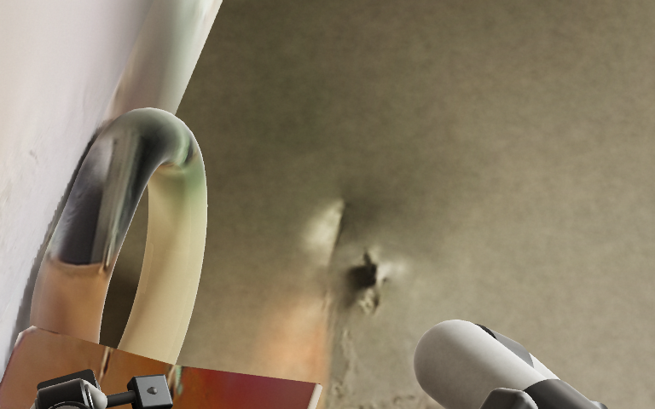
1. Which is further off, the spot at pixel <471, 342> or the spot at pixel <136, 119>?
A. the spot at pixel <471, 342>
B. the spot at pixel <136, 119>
B.
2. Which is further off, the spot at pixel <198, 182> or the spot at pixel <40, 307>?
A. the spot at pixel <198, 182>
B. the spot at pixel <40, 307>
A.
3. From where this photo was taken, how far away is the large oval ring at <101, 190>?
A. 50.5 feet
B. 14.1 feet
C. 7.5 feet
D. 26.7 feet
C.
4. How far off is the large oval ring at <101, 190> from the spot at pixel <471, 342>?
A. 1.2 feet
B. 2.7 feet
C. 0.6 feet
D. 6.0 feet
B.
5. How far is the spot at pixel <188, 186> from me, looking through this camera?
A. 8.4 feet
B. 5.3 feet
A.
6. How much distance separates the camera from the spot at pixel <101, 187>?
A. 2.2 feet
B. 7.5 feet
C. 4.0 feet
B.
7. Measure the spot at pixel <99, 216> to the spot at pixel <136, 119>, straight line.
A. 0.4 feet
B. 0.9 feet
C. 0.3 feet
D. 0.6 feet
D.
